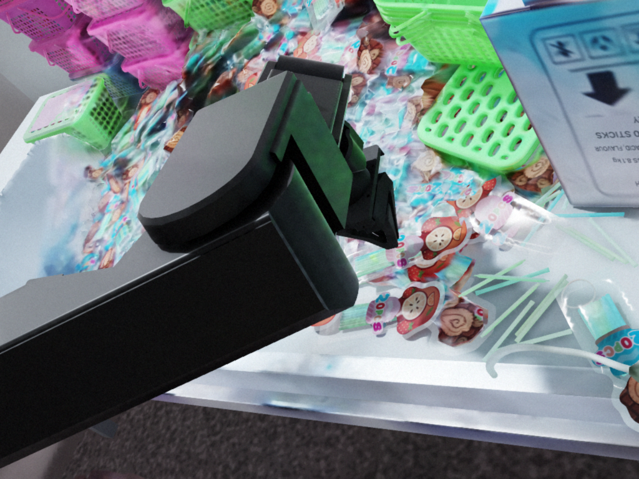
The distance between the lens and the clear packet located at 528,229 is 29.2 inches.
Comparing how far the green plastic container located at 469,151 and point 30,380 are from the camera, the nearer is point 30,380.
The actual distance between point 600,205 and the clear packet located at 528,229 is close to 2.9 inches.
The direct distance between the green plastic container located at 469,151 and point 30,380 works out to 21.6 inches.
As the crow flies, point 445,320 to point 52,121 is 42.0 inches.
